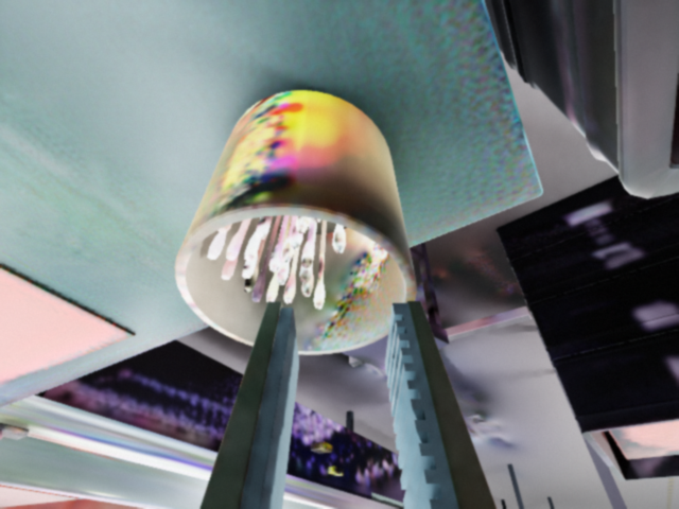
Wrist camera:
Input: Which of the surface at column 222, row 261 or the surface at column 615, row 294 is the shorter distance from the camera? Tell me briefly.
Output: The nearer one is the surface at column 222, row 261.
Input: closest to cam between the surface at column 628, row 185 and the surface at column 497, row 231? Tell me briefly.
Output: The surface at column 628, row 185 sits closer.
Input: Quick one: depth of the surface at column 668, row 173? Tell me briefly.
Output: Roughly 0.131 meters from the viewpoint.
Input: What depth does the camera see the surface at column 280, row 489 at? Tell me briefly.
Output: 0.066 meters.
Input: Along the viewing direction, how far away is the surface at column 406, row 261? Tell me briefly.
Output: It's roughly 0.102 meters from the lens.
